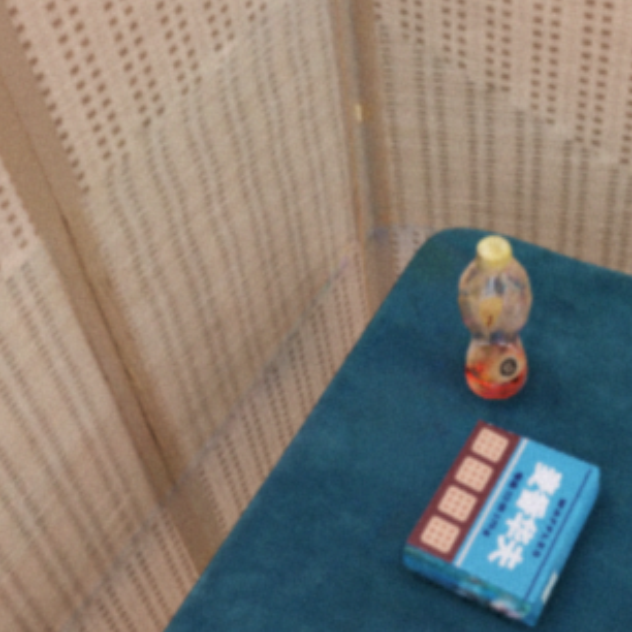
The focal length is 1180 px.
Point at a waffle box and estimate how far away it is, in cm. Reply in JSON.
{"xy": [515, 558], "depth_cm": 109.5}
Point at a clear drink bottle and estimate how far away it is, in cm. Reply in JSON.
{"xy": [482, 298], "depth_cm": 114.7}
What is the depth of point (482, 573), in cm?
108.9
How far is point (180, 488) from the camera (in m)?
1.679
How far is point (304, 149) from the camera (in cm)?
159.1
